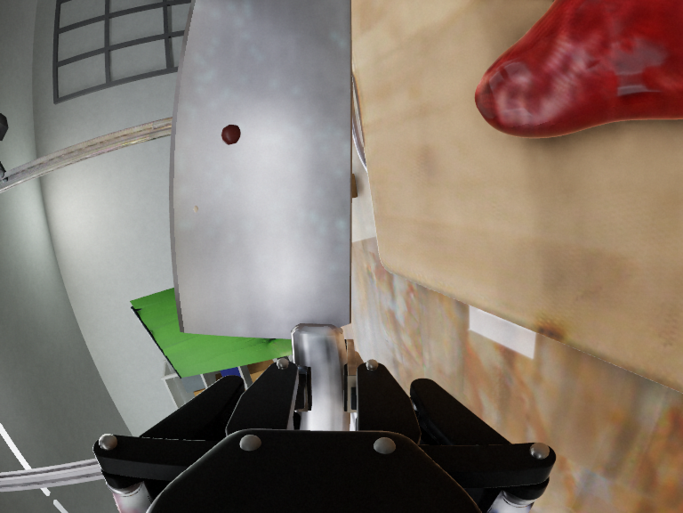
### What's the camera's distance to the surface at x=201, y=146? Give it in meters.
The depth is 0.133 meters.

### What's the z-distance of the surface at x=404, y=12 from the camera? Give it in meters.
That's 0.143 meters.

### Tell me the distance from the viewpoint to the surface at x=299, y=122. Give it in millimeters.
I'd say 129 millimeters.

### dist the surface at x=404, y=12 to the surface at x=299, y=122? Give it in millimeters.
Roughly 91 millimeters.

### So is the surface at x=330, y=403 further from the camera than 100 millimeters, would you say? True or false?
true

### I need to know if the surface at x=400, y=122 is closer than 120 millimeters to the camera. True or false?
false

